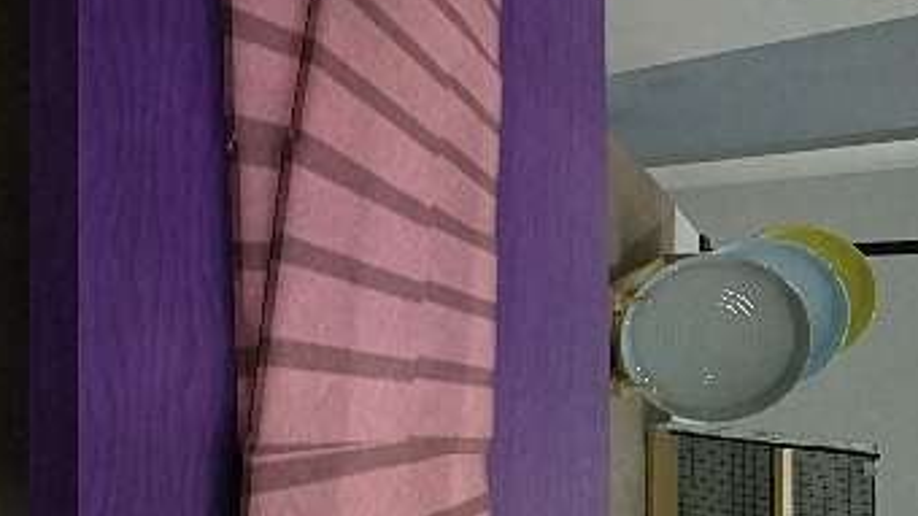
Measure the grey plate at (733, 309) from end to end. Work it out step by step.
Actual size: about 18.4 cm
Edges: (715, 253), (715, 424)
Size in pixels = 424 - 253 = 171 px
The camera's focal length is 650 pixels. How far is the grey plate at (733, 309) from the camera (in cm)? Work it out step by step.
Depth = focal length * actual size / size in pixels = 650 * 18.4 / 171 = 69.9 cm
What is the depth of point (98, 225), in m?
0.133
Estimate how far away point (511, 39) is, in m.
0.302
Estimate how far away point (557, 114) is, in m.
0.350
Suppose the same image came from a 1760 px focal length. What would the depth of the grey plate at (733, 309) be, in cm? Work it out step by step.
Depth = focal length * actual size / size in pixels = 1760 * 18.4 / 171 = 189.4 cm
